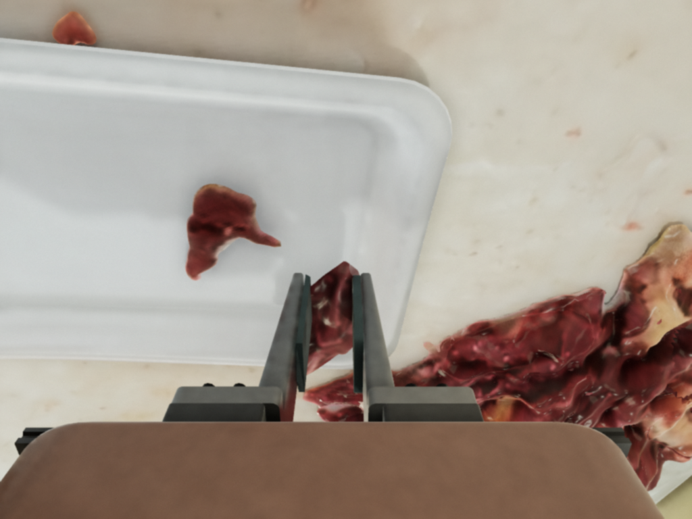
What's the camera depth reading for the beef crumb at (63, 34) (inches)? Approx. 6.5 inches.
i need the depth for the small red beef scrap at (212, 214)
Use inches. Approx. 8.0 inches.
depth of the spot at pixel (38, 317)
Use inches. Approx. 9.4 inches.
So how far is the beef crumb at (63, 34) from the small red beef scrap at (212, 214) (inches)? Approx. 3.0 inches.
Which is further off, the spot at pixel (38, 128) or the spot at pixel (80, 257)? The spot at pixel (80, 257).
For this image, determine the depth of the spot at pixel (463, 250). Use inches. Approx. 9.5 inches.
What distance separates the spot at pixel (41, 450) from the camera (inches)? Approx. 4.4 inches.
I'd like the distance from the camera to the spot at pixel (61, 258). Use inches. Approx. 8.8 inches.
